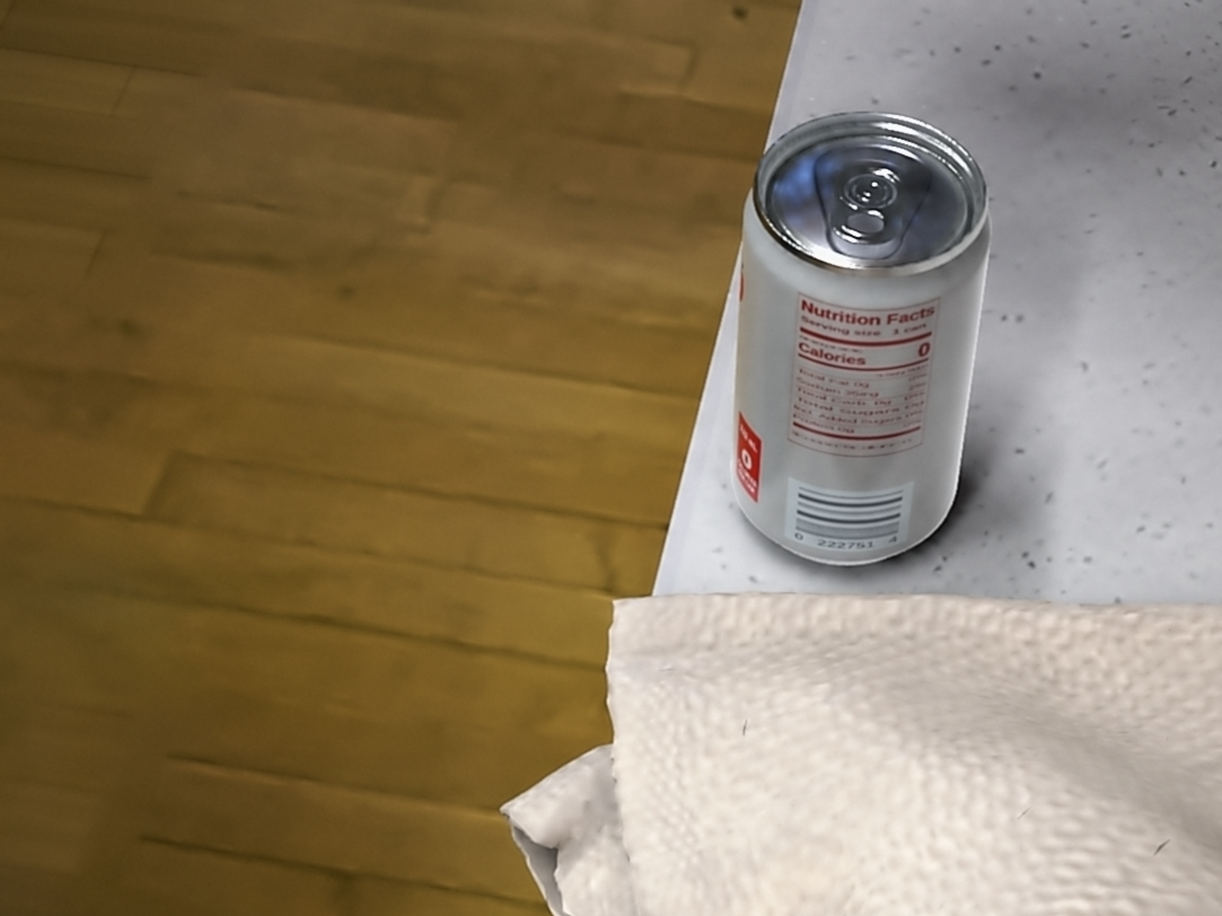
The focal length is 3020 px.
grip width for the soda can	5.6cm.
the soda can measured length	11.2cm.
camera-to-soda can distance	70.5cm.
